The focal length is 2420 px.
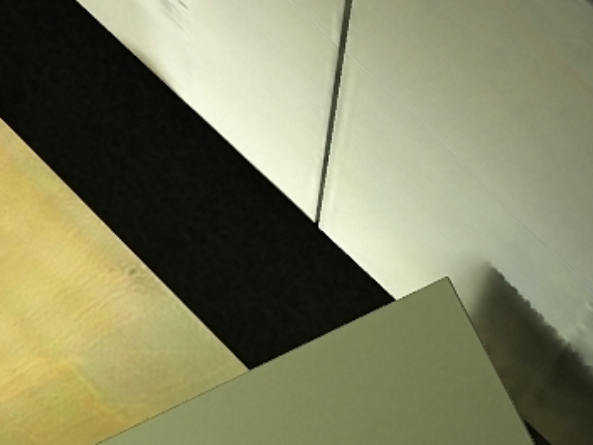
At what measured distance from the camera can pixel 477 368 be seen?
1385 millimetres

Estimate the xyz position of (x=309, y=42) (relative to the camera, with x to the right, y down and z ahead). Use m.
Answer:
(0.007, -0.100, 1.348)

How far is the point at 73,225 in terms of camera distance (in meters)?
2.190

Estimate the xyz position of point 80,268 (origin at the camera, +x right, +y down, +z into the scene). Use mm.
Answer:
(-196, 42, 2181)

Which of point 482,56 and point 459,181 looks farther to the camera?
point 459,181

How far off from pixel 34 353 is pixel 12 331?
28mm

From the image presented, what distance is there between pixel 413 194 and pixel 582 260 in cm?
18.8

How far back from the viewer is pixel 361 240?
1648 millimetres

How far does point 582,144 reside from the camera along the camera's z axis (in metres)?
1.121

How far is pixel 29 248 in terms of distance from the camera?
2184 mm

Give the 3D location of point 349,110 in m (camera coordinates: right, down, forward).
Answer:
(0.031, -0.065, 1.398)

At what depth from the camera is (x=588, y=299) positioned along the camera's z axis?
132.2cm

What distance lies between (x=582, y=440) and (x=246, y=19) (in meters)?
0.394

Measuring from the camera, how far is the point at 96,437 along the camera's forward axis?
214.7 centimetres

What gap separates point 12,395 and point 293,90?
0.773 m

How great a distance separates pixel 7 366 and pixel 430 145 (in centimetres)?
91.5

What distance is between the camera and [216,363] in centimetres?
216.5

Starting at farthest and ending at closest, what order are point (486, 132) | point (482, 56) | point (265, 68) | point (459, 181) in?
point (265, 68), point (459, 181), point (486, 132), point (482, 56)

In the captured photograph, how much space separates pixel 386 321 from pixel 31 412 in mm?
821

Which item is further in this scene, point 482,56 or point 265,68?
point 265,68

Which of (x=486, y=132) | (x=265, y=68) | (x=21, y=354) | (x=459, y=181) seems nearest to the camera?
(x=486, y=132)

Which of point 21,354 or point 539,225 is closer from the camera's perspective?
point 539,225

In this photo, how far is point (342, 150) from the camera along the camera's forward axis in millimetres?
1488
